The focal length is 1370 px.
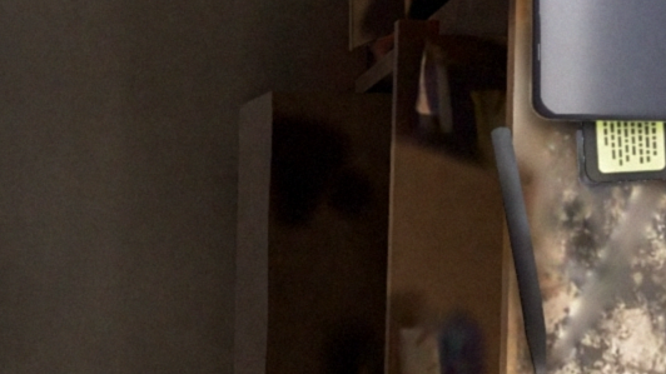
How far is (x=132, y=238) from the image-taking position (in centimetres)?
134.8

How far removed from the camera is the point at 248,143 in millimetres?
1282

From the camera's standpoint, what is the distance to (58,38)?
1.347 meters

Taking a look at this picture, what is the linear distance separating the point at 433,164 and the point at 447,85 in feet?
0.179

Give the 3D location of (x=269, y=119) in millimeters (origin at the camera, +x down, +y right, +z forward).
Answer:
(-56, -52, 1133)

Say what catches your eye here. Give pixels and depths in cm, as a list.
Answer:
- black tweezers (527, 269): 65.0 cm

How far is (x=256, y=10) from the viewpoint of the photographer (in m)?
1.371

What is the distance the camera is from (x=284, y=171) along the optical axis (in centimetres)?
112.5

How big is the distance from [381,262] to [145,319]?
319 millimetres

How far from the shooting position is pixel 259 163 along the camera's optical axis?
1.194 m

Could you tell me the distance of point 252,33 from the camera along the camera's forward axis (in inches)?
53.92

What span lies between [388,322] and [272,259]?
0.670ft

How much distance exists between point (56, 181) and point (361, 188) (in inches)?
14.29

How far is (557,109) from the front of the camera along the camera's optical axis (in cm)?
64.7

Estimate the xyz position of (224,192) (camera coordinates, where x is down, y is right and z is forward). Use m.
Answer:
(0.005, -0.108, 1.361)
